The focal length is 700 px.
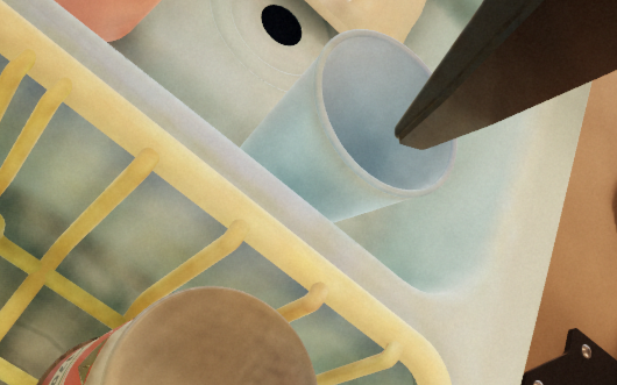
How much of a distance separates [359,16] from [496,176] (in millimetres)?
89

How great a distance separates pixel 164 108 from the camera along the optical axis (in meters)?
0.17

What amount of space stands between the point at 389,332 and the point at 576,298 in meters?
0.31

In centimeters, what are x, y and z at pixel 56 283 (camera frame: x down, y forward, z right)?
(2.4, 18.5, -6.5)

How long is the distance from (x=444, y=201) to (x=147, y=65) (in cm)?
11.2

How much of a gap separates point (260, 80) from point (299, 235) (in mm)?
102

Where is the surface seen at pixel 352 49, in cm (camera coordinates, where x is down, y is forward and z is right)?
(-4.1, 20.4, 1.3)

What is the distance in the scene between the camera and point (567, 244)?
17.70 inches

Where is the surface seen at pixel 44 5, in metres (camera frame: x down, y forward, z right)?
(-0.040, 0.158, -0.056)

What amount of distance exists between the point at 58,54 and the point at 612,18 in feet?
0.35

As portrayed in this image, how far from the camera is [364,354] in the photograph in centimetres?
19.5

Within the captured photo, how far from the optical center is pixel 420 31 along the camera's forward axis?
0.33 metres

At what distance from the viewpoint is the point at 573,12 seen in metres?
0.09

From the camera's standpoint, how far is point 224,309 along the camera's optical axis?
14.3cm

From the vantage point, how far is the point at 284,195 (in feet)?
0.58

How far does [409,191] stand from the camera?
0.19 metres

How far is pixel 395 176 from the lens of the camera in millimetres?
220
